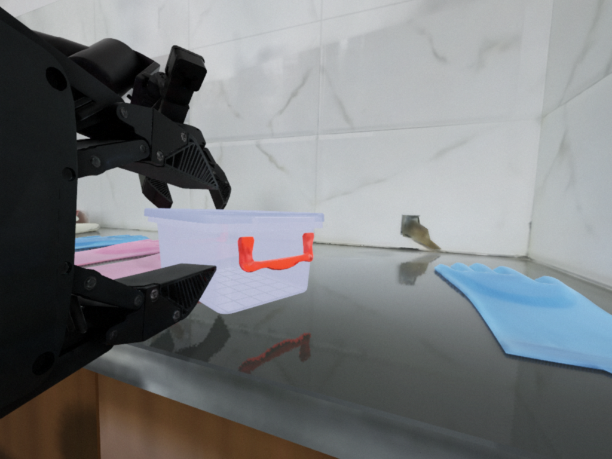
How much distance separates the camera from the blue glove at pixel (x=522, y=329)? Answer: 215 mm.
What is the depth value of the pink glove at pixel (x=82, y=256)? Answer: 455 mm.
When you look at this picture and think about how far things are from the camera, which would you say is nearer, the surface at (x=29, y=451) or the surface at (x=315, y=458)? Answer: The surface at (x=315, y=458).
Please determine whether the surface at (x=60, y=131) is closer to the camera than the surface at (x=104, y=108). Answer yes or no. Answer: Yes.
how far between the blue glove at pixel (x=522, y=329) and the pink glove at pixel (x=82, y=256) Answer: 618 mm.
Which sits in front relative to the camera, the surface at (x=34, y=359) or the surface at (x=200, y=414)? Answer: The surface at (x=34, y=359).
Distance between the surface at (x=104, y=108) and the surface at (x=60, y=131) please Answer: 43 mm.
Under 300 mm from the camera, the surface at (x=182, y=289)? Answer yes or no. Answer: Yes.
